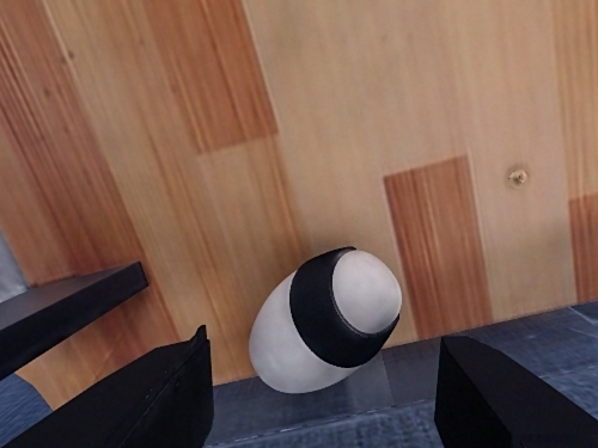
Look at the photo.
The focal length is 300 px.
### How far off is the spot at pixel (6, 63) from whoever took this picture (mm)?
Roughly 108 mm from the viewpoint.

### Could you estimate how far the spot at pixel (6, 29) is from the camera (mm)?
105 mm from the camera.

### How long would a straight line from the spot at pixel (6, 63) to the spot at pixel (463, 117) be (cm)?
About 15.1 cm.

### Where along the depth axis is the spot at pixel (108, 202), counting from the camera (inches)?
4.5 in, roughly.

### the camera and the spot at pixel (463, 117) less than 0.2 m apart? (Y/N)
Y

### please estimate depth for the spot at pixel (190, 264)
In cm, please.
11.7 cm, roughly.

